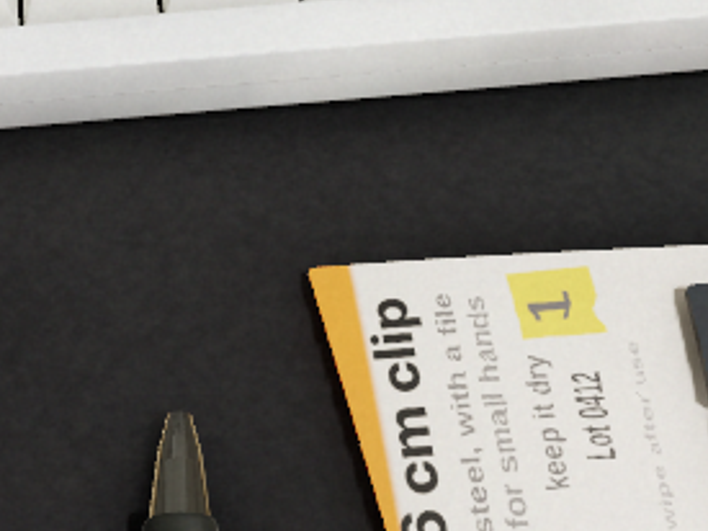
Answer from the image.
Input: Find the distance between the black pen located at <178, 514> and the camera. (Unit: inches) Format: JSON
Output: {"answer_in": 6.8}
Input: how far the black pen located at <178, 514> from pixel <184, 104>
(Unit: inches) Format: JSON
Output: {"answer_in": 3.0}
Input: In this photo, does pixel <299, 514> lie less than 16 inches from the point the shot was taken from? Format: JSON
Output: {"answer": true}
